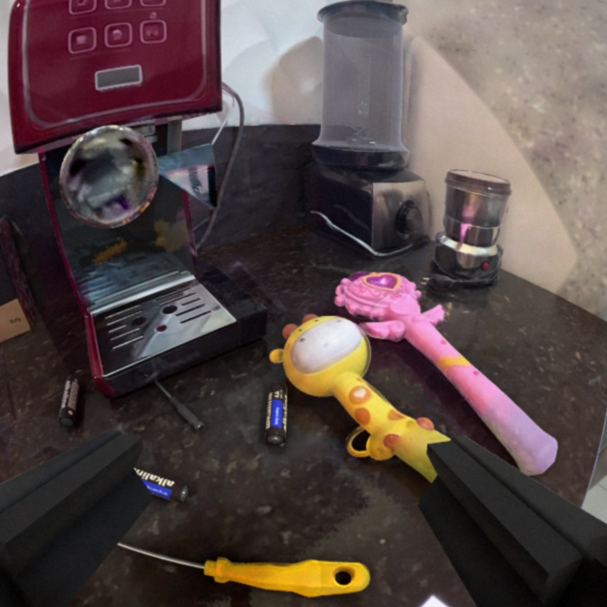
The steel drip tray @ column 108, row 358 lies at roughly 8.5 inches from the camera.
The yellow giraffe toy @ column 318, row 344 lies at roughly 8.4 inches from the camera.
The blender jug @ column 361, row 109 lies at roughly 15.6 inches from the camera.
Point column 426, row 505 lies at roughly 2.7 inches from the camera.
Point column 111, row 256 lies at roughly 10.2 inches from the camera.
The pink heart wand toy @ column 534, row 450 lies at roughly 5.9 inches from the camera.
